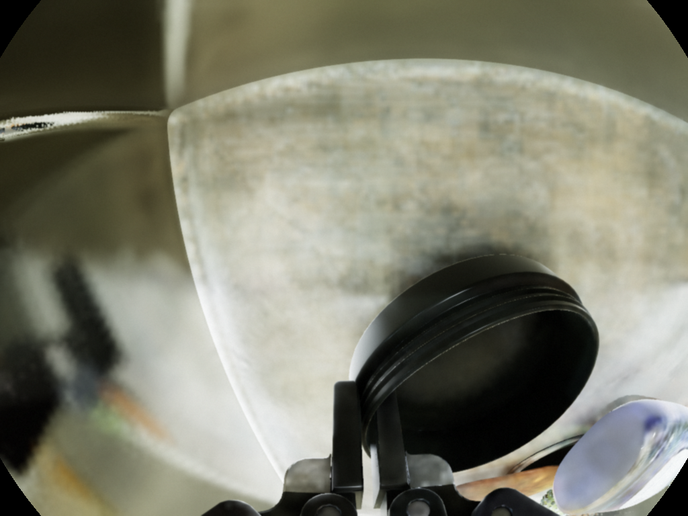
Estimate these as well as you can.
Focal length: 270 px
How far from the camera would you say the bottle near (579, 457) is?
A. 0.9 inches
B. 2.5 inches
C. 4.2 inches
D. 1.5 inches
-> C. 4.2 inches
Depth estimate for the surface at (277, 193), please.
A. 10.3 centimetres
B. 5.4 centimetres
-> A. 10.3 centimetres
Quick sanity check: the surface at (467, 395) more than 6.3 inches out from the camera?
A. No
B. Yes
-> A. No
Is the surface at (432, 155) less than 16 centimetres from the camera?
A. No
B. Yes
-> B. Yes
